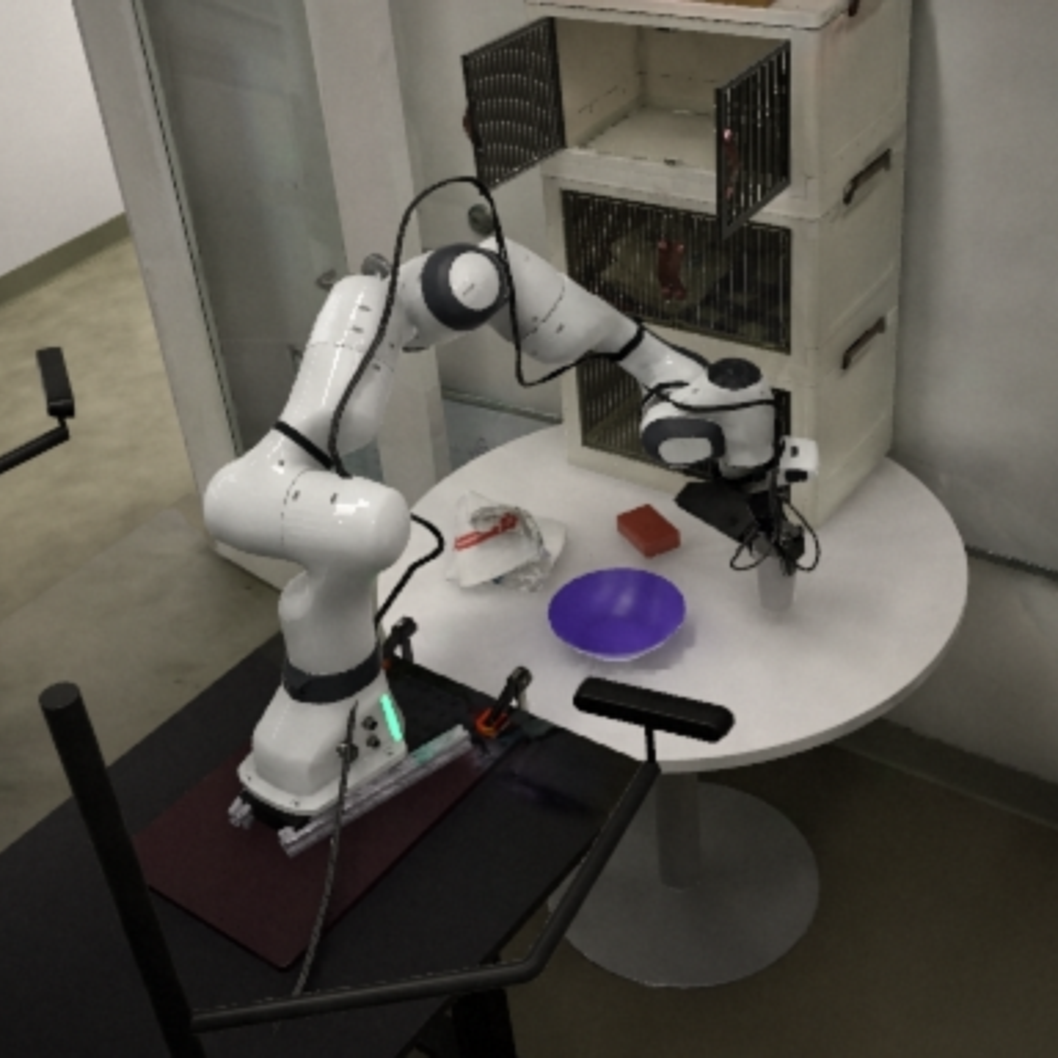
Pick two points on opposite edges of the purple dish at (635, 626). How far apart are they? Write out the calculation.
Physical span ≈ 20.0 cm
Edge pixels: (548, 614), (685, 614)
Span in the image = 685 − 548 = 137 px
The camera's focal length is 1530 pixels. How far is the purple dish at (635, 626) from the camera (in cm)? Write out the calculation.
Depth = focal length × physical span / span in the image = 1530 × 20.0 / 137 = 223.4 cm
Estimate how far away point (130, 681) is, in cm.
349.8
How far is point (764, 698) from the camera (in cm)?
211.5
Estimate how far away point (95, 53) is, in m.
3.130
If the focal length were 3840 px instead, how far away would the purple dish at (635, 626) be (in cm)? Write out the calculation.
Depth = focal length × physical span / span in the image = 3840 × 20.0 / 137 = 560.6 cm
